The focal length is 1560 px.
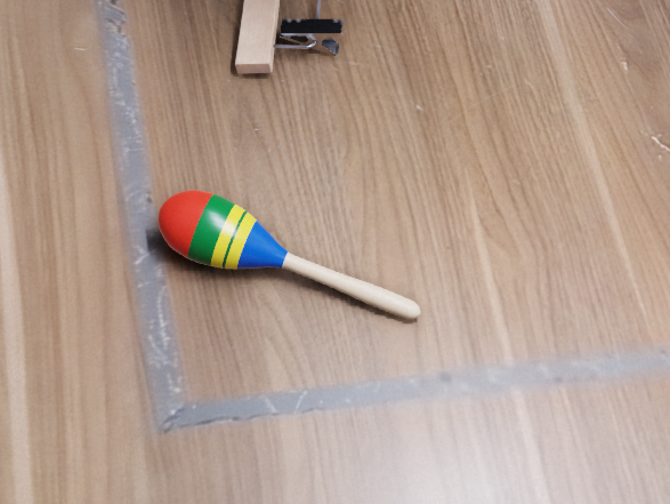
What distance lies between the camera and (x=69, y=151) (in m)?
1.183

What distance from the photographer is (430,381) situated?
1.092m

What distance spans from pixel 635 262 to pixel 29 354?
445 mm

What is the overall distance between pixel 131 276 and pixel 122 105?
0.155 metres

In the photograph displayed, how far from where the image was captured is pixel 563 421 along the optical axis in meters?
1.081

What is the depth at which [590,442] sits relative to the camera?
42.22 inches

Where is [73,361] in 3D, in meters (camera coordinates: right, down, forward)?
(-0.180, 0.076, 1.085)

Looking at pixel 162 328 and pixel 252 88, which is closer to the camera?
pixel 162 328

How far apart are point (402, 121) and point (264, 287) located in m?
0.187

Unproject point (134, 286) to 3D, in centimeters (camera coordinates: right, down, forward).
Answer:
(-14.3, 2.5, 112.1)

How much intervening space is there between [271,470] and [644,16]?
0.518m

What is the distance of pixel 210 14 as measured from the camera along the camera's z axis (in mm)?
1266

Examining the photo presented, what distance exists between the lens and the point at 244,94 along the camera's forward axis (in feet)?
4.014

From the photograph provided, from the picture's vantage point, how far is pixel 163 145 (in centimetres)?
119.1

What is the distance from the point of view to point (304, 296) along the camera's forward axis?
44.28 inches

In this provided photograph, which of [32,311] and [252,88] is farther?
[252,88]
